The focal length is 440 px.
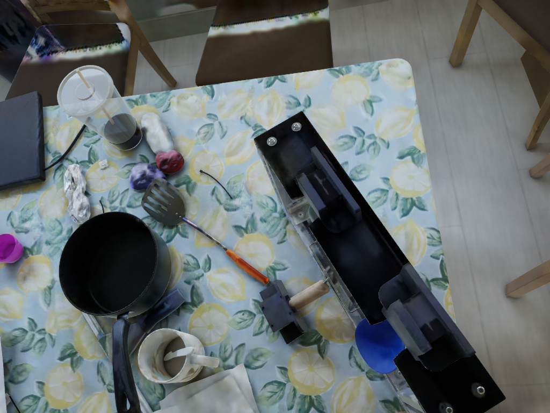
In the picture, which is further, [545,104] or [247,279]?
[545,104]

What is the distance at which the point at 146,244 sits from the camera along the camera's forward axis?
877 mm

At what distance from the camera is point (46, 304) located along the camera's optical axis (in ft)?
2.853

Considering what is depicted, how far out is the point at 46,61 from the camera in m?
1.481

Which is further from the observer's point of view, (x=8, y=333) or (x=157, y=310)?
(x=8, y=333)

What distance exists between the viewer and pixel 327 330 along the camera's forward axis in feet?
2.532

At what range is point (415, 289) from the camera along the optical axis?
45.0cm

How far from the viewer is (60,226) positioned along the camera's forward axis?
92.5 centimetres

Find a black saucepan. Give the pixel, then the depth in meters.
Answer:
[106,268], 0.872 meters

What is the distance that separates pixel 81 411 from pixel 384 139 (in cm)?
75.6

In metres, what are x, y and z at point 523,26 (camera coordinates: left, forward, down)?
(-0.730, 1.302, -0.527)

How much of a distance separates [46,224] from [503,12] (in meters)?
1.405

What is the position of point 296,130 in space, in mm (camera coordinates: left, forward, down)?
(-29, 610, -104)

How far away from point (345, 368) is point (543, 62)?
3.712ft

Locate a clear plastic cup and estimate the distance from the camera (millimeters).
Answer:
(111, 125), 857 millimeters

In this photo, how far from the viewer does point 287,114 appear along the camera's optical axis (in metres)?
0.934

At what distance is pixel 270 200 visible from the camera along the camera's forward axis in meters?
0.872

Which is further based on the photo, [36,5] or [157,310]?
[36,5]

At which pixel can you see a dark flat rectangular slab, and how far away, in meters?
[28, 120], 1.011 meters

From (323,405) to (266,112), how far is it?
0.577 meters
